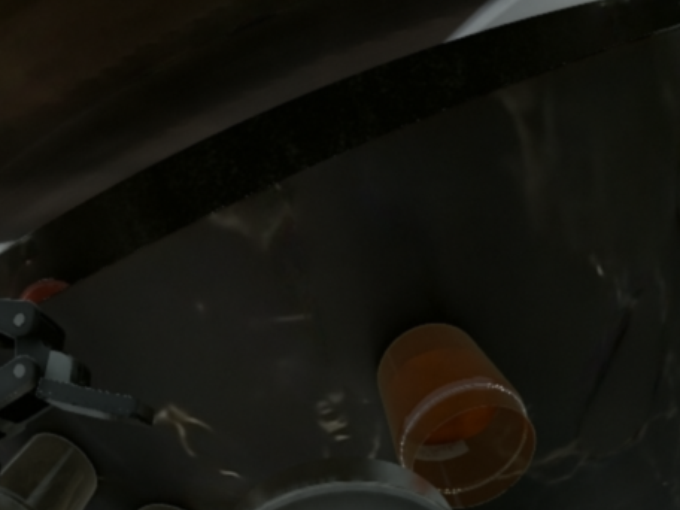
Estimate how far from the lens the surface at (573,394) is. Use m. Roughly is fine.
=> 0.33m
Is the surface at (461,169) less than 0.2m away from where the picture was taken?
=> no
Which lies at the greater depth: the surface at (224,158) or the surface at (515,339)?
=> the surface at (224,158)
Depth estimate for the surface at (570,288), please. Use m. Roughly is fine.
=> 0.31m
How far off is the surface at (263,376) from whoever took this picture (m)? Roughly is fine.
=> 0.31m
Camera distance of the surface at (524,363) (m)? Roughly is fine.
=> 0.32m
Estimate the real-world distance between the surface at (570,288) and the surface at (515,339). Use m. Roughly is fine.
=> 0.06m
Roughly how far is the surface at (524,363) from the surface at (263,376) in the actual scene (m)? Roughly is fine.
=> 0.21m
